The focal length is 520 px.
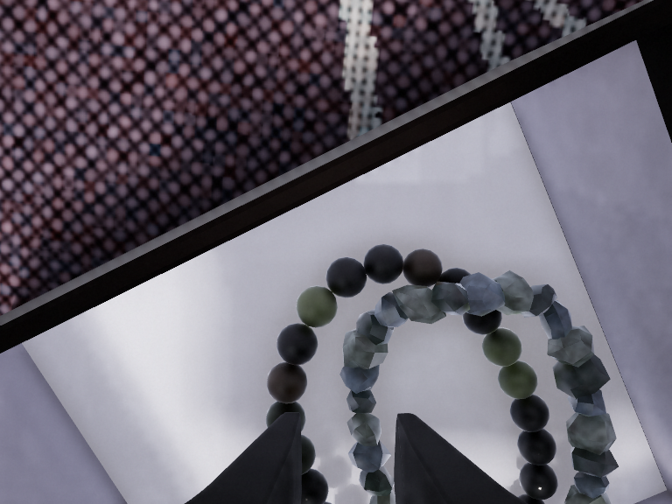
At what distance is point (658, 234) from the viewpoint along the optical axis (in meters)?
0.07

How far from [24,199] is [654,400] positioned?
130 millimetres

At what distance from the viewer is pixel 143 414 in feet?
0.36

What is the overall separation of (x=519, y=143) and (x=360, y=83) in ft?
0.11

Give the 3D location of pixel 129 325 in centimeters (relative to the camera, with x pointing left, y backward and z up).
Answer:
(4.2, -10.6, -1.5)

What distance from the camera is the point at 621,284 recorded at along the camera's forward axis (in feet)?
0.29

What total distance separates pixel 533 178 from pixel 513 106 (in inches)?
0.57

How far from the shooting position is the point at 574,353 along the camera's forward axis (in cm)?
9.3

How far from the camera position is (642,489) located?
0.12 meters

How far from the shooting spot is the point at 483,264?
4.11 inches

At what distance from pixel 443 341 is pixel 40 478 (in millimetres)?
81

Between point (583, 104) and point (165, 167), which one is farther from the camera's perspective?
point (165, 167)

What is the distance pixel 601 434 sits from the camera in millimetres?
94

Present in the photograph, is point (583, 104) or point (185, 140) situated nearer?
point (583, 104)

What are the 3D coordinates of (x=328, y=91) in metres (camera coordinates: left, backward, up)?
(0.001, -0.102, 0.032)

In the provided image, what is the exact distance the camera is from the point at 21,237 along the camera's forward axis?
107 millimetres
